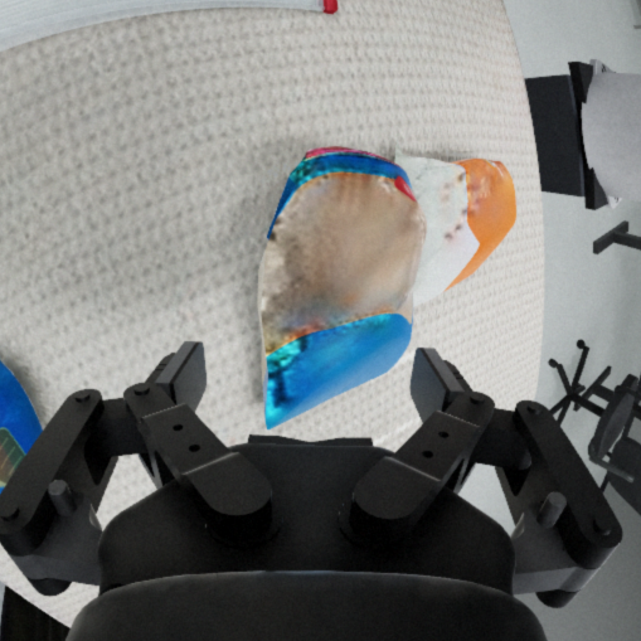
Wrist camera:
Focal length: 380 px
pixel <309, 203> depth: 164 mm.
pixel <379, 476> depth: 65 mm.
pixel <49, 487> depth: 61 mm.
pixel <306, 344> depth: 193 mm.
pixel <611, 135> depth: 284 mm.
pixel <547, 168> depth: 373 mm.
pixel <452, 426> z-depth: 85 mm.
